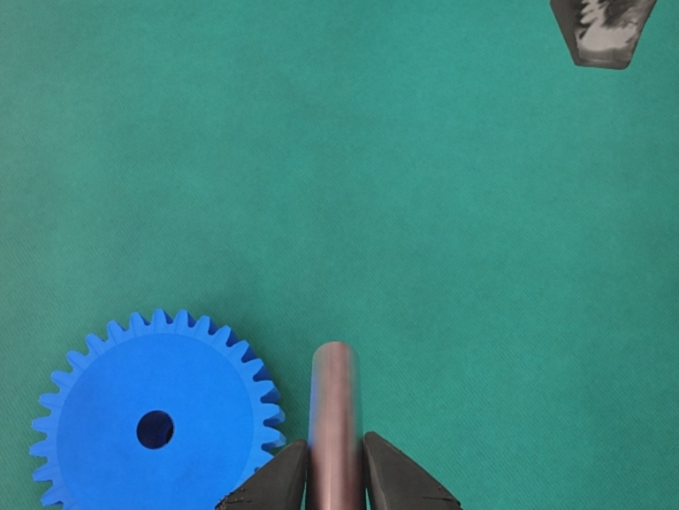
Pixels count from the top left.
How far would I have to move to get from the metal cylinder at (337, 424) to the blue gear at (123, 461) in a straight line (millimetres)? 149 mm
How far is the metal cylinder at (337, 424) from where the picture was taken (millimetres)? 142 mm
What depth would a depth sensor at the camera report for the spot at (670, 267) (millimetres)? 334 mm
depth of the spot at (670, 415)
[millimetres] 310 mm
How far is it from the spot at (569, 128) over to the spot at (670, 415) (millimetres)? 153 mm
depth check: the spot at (312, 88) beyond the blue gear at (123, 461)? (Y/N) Y
